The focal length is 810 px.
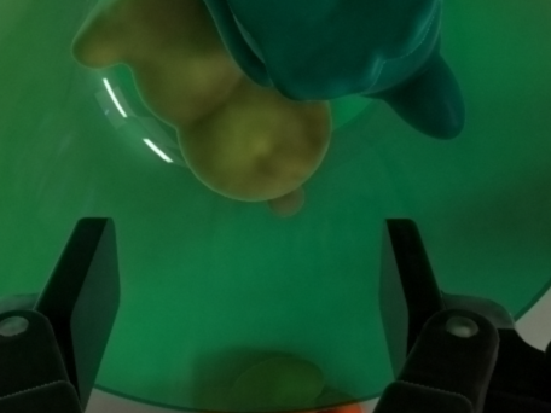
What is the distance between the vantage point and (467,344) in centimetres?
12.6

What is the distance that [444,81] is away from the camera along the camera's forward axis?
0.194 m

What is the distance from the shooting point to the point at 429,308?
0.454 feet

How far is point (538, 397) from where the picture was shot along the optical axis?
124 mm

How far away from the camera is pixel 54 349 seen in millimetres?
124

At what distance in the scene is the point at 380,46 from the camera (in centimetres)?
15.3

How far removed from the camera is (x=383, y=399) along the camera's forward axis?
109 mm
